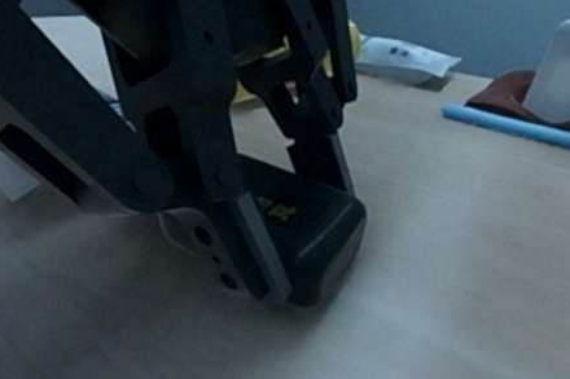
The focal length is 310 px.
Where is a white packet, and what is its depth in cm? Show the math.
Pixel: (384, 64)
Edge pixels: (403, 81), (411, 44)
Size in pixels = √((411 - 403)² + (81 - 44)²) = 38 px
True size ≈ 4.6 cm
Depth = focal length × true size / size in pixels = 310 × 4.6 / 38 = 37.5 cm
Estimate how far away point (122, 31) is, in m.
0.072
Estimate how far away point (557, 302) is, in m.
0.124
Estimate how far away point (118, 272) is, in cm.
12.0
